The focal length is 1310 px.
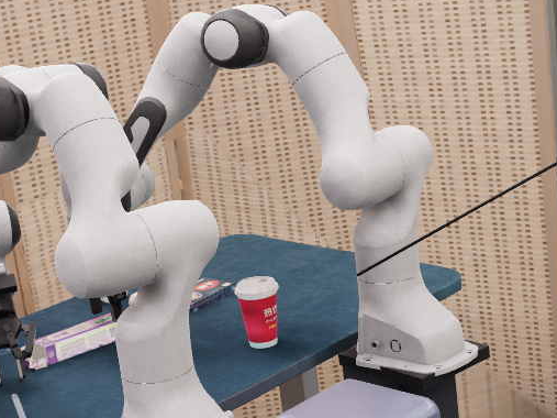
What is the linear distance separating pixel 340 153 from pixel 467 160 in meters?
1.226

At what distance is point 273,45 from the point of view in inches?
88.31

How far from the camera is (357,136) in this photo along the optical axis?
2.177 m

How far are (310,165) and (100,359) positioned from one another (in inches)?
44.98

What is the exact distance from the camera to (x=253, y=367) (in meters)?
2.364

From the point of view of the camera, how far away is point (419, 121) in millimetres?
3369

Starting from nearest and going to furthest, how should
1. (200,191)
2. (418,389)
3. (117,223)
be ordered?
(117,223) → (418,389) → (200,191)

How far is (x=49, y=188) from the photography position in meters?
3.238

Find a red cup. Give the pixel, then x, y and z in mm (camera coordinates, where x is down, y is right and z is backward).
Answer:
[264, 337], at (237, -26, -2442)

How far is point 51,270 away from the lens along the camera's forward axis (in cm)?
327.2

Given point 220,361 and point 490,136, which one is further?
point 490,136

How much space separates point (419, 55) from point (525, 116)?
1.030 feet

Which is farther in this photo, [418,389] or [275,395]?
[275,395]

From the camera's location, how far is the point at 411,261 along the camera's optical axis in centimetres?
225.5

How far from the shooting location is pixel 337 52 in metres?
2.228

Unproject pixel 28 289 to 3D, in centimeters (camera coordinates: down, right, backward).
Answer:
(19.8, -61.5, -323.7)

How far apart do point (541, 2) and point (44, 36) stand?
46.81 inches

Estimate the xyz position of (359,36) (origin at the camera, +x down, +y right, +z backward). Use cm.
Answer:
(-44.3, 21.0, -338.5)
